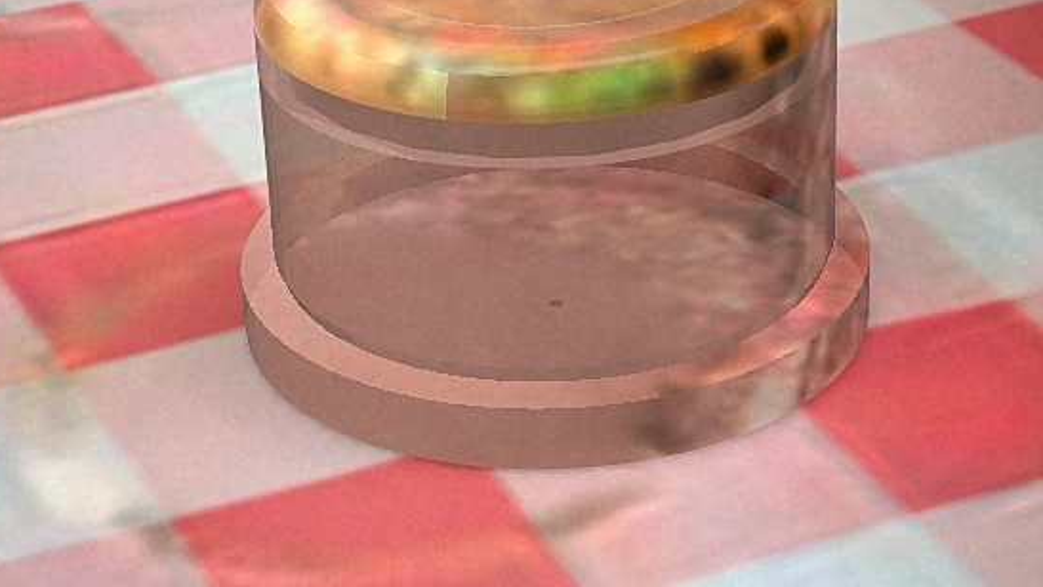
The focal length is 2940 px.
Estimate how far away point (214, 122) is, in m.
0.458
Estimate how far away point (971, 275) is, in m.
0.402
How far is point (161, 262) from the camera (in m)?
0.418
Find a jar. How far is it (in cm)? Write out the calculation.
Pixel: (399, 330)
Endpoints: (240, 275), (869, 254)
Size in pixels = sqrt((869 - 240)**2 + (275 - 254)**2) = 629 px
Actual size ~ 8.3 cm
Depth = focal length * actual size / size in pixels = 2940 * 8.3 / 629 = 38.8 cm
